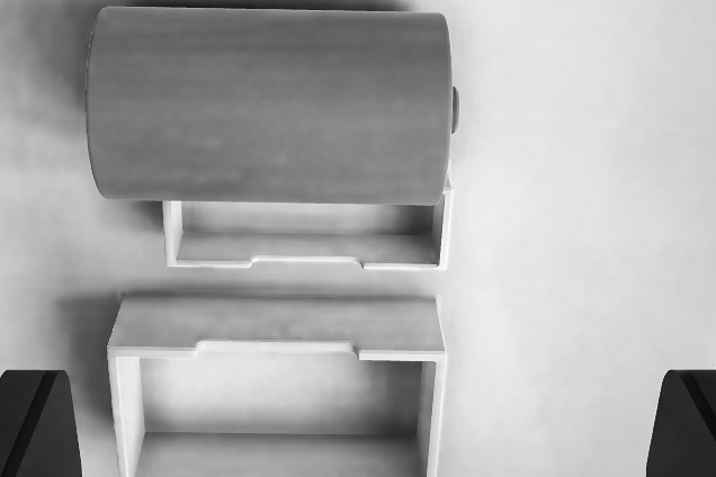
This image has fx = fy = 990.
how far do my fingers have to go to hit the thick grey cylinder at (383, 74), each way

0.4 centimeters right / 3.1 centimeters up / 4.6 centimeters forward

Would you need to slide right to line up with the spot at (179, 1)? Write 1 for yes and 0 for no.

0

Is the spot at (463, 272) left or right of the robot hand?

right

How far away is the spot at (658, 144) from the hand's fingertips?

roughly 9.6 centimeters

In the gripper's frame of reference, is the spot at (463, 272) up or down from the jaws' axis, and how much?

2.3 centimeters down

